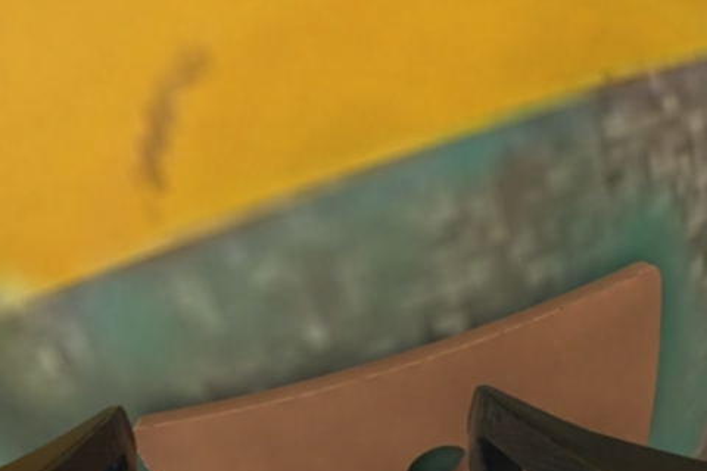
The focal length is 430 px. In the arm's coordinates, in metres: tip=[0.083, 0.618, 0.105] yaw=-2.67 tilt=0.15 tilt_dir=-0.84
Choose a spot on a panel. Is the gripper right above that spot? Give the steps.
Panel: pixel (330, 462)
Where the gripper would land: (299, 346)
Offset right in the picture ≈ 0.009 m
Offset up in the picture ≈ -0.043 m
Picture right, in the arm's axes = (cos(yaw), sin(yaw)) = (cos(-2.67), sin(-2.67)) = (-0.891, -0.454)
Picture up, in the arm's axes = (-sin(yaw), cos(yaw)) = (0.454, -0.891)
Move = offset right * picture right + offset up * picture up = 0.009 * (-0.891, -0.454) + (-0.043) * (0.454, -0.891) = (-0.028, 0.034) m
Goal = tip + move = (0.083, 0.618) + (-0.028, 0.034) = (0.055, 0.652) m
Length of the move = sqrt((-0.028)^2 + 0.034^2) = 0.044 m
Lined up (within 0.02 m)? 0.044 >= 0.02, so no
